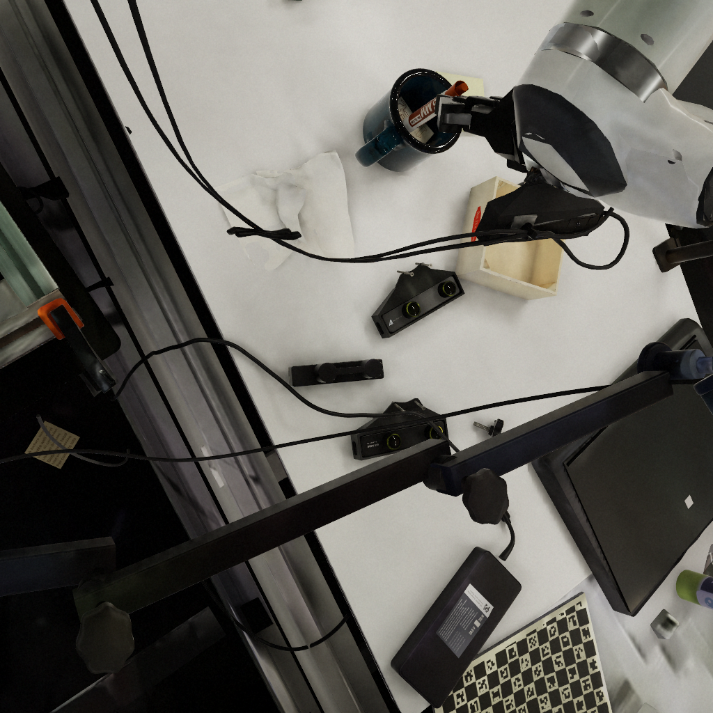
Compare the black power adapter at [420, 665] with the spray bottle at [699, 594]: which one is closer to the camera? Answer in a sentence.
Comparing the black power adapter at [420, 665] and the spray bottle at [699, 594], the smaller distance from the camera belongs to the black power adapter.
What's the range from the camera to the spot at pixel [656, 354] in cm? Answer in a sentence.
Looking through the camera, the spot at pixel [656, 354] is about 54.2 centimeters away.
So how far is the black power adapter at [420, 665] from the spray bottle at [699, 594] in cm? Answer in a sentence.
The real-world distance between the black power adapter at [420, 665] and the spray bottle at [699, 594] is approximately 50.1 centimeters.
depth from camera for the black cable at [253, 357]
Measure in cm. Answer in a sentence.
The black cable at [253, 357] appears at a camera distance of 79.1 centimeters.
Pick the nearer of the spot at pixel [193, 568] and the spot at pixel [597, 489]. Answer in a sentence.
Out of the spot at pixel [193, 568] and the spot at pixel [597, 489], closest to the camera is the spot at pixel [193, 568].
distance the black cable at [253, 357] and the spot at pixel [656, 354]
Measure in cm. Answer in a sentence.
The actual distance between the black cable at [253, 357] and the spot at pixel [656, 354] is close to 44.7 centimeters.
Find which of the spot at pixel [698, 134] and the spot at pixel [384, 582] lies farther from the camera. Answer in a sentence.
For the spot at pixel [698, 134] versus the spot at pixel [384, 582], the deeper object is the spot at pixel [384, 582].
